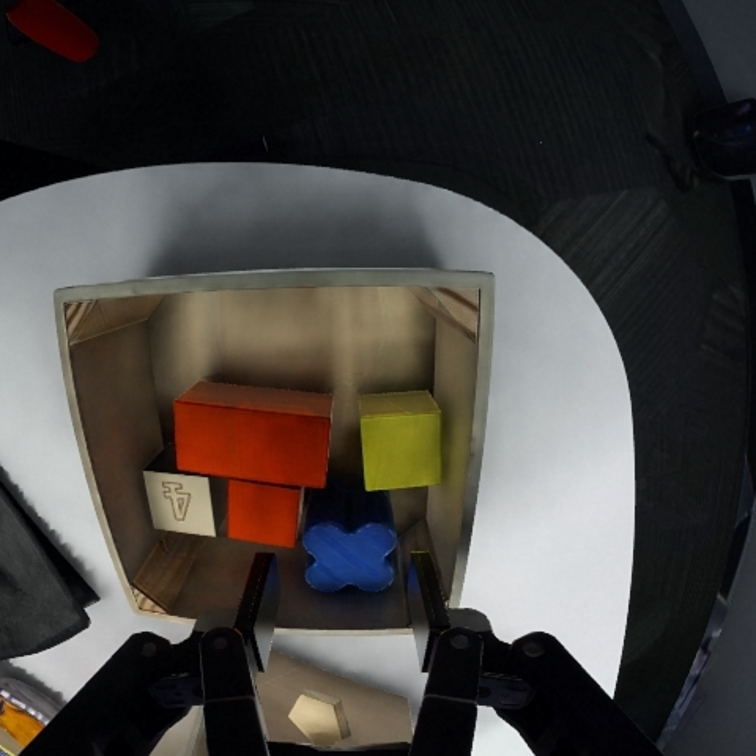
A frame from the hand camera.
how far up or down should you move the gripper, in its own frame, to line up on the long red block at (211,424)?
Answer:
It's 1.8 in up.
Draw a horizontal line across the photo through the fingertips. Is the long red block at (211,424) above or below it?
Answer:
In the photo, the long red block at (211,424) is above the fingertips.
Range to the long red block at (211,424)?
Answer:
It's about 5.8 in away.
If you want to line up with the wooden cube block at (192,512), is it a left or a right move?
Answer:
It's left for the wooden cube block at (192,512).
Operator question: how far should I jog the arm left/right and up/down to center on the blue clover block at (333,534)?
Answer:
Shift 0.1 in left and 0.2 in up.
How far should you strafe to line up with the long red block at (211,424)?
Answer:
1.9 in left.
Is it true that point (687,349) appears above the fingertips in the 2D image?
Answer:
Yes.
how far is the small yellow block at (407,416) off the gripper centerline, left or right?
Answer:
About 0.9 in right.
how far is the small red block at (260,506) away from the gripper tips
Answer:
It measures 1.6 in.
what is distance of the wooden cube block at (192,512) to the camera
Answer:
Maybe 6.2 in.
